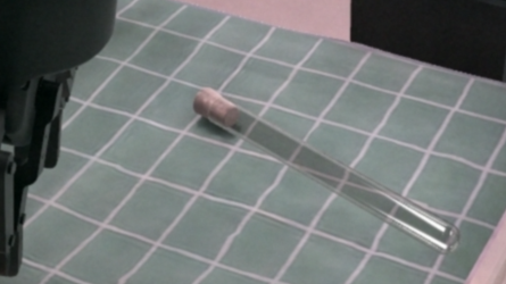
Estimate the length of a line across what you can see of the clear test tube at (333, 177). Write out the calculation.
Physical span ≈ 1.9 cm
Opposite edges: (327, 188), (342, 162)
Span in the image = sqrt((342 - 327)^2 + (188 - 162)^2) = 30 px
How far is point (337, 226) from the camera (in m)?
0.613
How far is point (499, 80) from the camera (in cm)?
83.3
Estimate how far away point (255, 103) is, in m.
0.703
